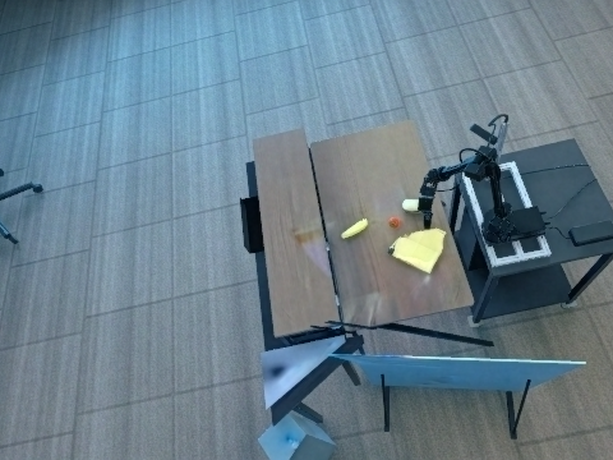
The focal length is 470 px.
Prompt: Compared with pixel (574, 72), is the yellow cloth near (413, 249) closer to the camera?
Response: yes

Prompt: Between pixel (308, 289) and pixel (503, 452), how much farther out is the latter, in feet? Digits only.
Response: 1.3

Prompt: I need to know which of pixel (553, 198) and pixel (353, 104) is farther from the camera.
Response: pixel (353, 104)

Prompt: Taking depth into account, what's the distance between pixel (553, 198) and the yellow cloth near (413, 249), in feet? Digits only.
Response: 1.8

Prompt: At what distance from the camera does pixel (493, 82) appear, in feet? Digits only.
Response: 9.2

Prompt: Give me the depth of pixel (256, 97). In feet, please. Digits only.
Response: 10.3

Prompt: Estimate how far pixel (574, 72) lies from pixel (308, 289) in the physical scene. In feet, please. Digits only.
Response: 7.5

